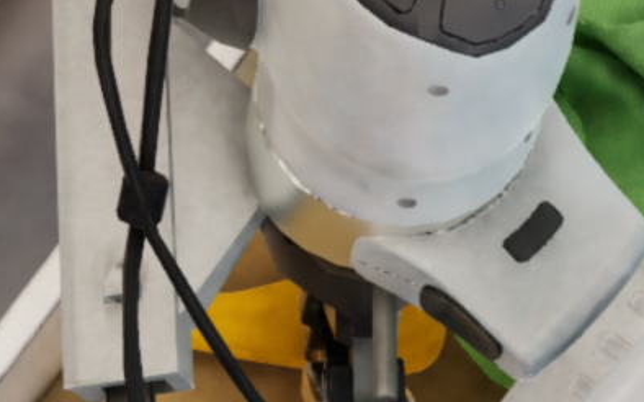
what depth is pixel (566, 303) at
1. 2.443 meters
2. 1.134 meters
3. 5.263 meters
2.
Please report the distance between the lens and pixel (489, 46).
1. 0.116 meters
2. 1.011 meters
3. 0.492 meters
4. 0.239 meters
2.
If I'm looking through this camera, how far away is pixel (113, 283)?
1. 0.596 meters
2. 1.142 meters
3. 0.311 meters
2.
